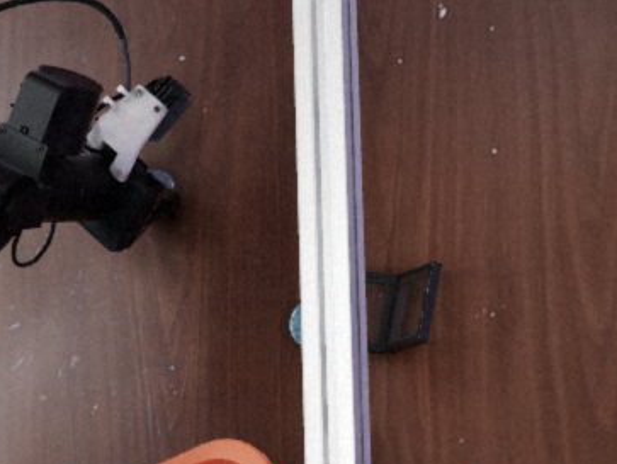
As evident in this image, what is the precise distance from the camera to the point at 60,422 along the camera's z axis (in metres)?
3.297

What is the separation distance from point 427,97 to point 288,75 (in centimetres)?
13.0

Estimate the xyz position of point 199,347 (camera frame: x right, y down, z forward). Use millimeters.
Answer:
(-93, 99, 3277)

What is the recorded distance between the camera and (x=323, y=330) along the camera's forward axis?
2152 mm

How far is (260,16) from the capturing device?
3.357m

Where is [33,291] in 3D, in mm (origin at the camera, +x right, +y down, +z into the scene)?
(-240, 52, 3344)

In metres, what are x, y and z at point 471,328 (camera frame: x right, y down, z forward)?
(0.136, 0.081, 3.204)

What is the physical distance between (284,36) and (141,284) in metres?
0.250

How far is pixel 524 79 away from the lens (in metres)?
3.259

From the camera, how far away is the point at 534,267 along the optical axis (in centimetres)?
320.3

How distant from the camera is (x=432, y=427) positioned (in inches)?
125.50

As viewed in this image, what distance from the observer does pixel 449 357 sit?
3.202 metres

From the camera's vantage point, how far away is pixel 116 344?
10.837 feet

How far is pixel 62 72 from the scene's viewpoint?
3.169 meters

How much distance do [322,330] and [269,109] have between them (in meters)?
1.186
